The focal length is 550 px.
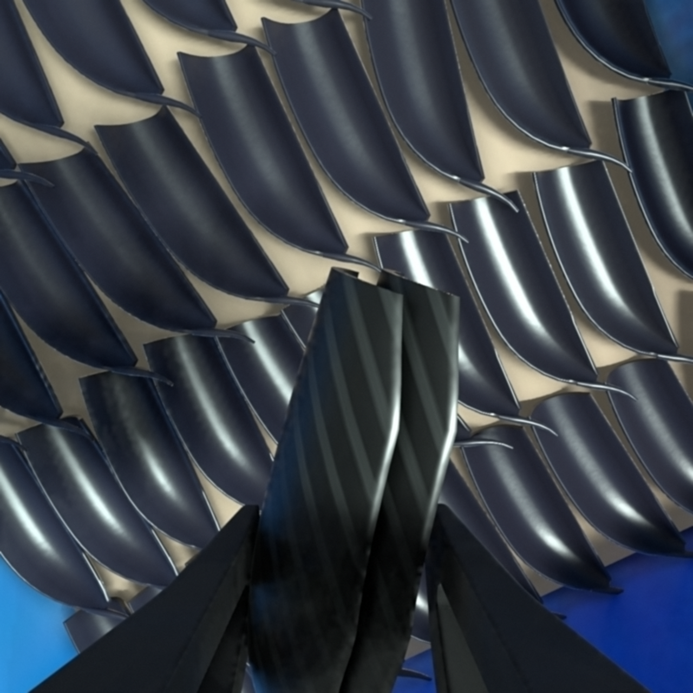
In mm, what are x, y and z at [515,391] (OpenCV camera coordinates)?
(81, 22, 266)

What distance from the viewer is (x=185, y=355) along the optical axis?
258 millimetres

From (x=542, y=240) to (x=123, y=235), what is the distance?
0.622 feet

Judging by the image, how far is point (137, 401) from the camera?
0.264m

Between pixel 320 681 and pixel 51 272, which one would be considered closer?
pixel 320 681

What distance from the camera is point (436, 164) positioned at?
23.2cm

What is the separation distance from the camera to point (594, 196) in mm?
242

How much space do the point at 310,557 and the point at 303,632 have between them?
0.012m

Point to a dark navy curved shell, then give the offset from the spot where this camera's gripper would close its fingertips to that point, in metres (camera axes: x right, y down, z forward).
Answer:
(536,330), offset (0.089, -0.044, 0.145)

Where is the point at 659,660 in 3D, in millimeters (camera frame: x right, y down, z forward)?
(129, 129, 228)

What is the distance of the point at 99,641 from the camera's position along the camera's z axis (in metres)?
0.065

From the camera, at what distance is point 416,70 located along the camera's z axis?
0.775 feet

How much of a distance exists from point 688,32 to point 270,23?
0.536 feet

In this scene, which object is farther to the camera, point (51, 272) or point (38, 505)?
point (38, 505)

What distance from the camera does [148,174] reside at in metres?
0.241

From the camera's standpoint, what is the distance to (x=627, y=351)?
0.262m

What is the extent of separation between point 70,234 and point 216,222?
62 mm

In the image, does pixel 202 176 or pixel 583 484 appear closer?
pixel 202 176
